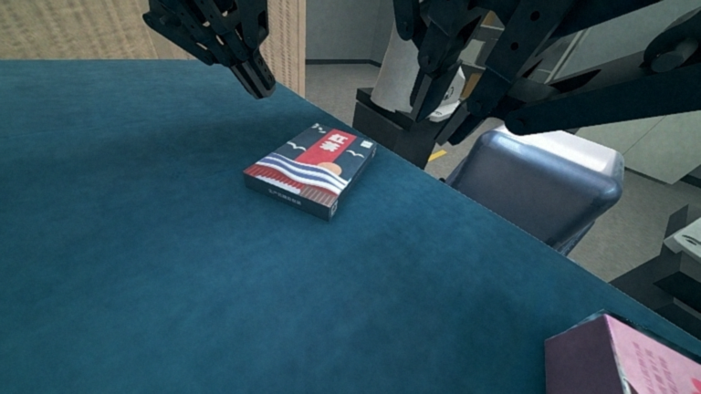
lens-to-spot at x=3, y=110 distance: 10 in
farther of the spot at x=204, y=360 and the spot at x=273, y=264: The spot at x=273, y=264
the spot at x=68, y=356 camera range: 4 in
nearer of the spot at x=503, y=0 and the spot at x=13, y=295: The spot at x=503, y=0
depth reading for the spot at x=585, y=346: 5 in
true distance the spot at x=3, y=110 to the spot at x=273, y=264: 16 in
